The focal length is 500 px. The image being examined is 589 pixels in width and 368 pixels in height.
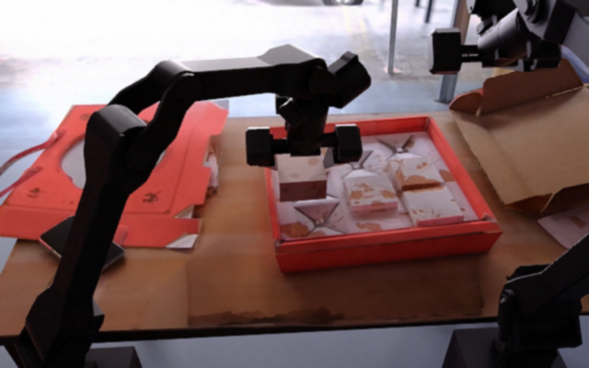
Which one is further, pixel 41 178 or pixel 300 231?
pixel 41 178

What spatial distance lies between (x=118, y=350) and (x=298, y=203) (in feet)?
1.272

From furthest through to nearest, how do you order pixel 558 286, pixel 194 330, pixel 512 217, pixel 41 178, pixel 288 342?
1. pixel 288 342
2. pixel 41 178
3. pixel 512 217
4. pixel 194 330
5. pixel 558 286

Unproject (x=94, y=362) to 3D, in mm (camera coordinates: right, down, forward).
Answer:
(-277, 248, 688)

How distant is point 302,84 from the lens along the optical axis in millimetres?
640

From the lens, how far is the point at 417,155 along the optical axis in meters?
1.035

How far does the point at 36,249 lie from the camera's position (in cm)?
89.1

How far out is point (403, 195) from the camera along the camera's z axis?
2.996 feet

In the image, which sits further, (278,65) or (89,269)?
(278,65)

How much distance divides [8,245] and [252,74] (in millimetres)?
1689

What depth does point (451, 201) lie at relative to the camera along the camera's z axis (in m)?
0.887

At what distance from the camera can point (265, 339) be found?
5.117ft

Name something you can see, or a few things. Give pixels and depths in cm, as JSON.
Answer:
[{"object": "small white box", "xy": [377, 192], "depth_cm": 91.3}, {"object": "flat red packaging", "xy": [25, 152], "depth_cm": 108.6}]

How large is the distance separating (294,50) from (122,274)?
0.479 metres

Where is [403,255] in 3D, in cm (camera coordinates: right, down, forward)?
(18.5, 12.1, 84.5)

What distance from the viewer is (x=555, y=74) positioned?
1188 mm

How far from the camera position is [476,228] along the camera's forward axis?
0.832m

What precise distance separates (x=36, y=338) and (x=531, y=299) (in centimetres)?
59.1
